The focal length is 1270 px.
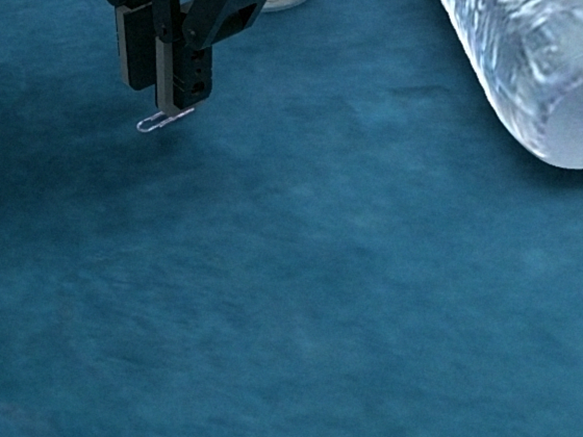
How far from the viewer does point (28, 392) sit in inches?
16.42

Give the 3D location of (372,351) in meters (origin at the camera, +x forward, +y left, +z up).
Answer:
(0.438, -0.027, -0.045)

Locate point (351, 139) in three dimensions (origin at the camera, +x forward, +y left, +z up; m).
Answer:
(0.523, -0.025, 0.032)

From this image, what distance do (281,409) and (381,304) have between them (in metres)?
0.060

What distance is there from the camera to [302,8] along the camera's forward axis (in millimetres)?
596

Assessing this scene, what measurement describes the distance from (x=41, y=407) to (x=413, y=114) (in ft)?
0.691

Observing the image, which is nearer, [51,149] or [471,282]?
[471,282]

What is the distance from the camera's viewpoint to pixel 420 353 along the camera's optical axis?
0.438m

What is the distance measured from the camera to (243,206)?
19.30 inches

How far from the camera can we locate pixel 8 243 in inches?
18.48

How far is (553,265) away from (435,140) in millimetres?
81

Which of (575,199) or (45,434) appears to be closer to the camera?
(45,434)

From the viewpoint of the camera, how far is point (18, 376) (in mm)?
422

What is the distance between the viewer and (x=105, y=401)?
41.6 centimetres

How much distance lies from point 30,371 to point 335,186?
5.72 inches

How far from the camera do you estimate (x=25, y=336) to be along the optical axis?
0.435 m
